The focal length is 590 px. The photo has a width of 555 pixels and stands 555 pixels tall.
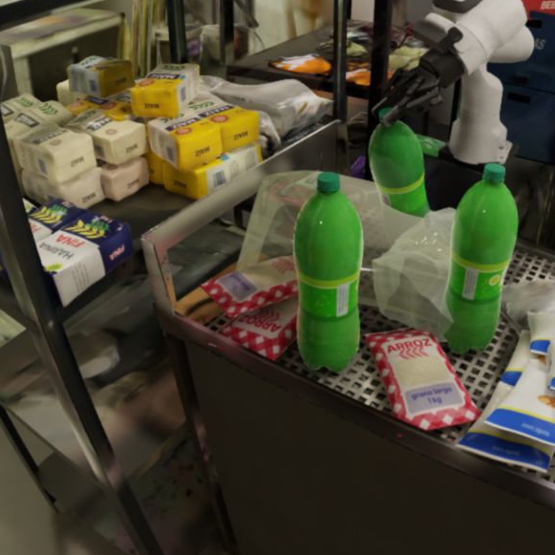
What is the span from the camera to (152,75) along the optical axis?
114.8 centimetres

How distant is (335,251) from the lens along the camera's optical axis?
2.639ft

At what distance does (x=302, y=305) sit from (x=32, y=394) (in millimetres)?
819

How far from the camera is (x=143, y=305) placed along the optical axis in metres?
1.601

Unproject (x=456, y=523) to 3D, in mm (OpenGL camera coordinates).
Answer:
(279, -405, -869)

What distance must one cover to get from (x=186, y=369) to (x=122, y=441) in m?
0.256

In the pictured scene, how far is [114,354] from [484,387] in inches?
36.24

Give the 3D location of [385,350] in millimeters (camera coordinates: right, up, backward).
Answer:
(176, -120, -951)

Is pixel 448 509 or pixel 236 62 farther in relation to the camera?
pixel 236 62

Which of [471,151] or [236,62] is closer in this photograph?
[471,151]

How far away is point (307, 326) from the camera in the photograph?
908 mm

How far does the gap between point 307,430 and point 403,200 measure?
46.4 cm

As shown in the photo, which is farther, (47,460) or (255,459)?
(47,460)

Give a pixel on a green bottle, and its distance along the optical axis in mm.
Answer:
(394,159), 1020 mm

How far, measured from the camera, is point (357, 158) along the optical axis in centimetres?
229.4

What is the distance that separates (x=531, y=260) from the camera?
3.916ft

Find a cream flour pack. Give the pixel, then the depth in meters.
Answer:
[121,142], 1.094 meters

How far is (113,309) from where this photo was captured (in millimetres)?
1594

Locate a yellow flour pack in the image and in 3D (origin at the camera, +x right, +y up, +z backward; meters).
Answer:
(179, 85), at (-0.201, 0.374, -1.113)

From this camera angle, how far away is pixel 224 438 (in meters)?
1.191
